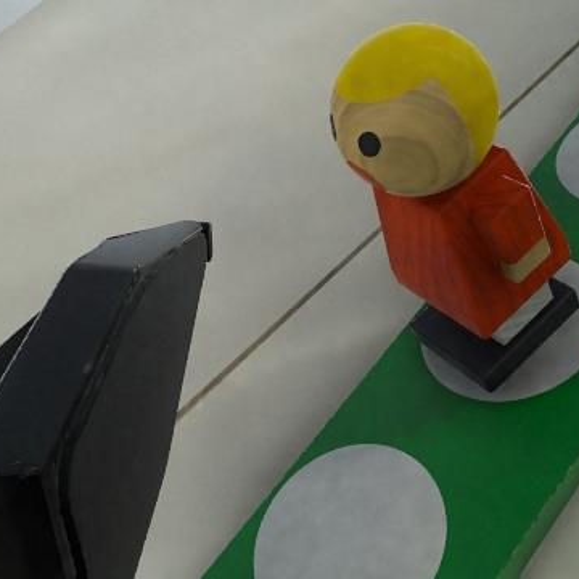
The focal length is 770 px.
fingertips to the spot at pixel <314, 37>, forward component along the gripper's axis only, in inches?
9.7 inches.
If you want to line up with the red doll at <464, 187>, is it a left or a right move?
Right.
Tell me the along-axis distance from the gripper's tips to the red doll at <464, 187>. Report lengths in inches.
1.5 inches.
Looking at this frame, how far are the fingertips from the spot at pixel <232, 365>, in inches?
5.1 inches.
is the spot at pixel <314, 37> on the gripper's right side
(yes/no)
No.
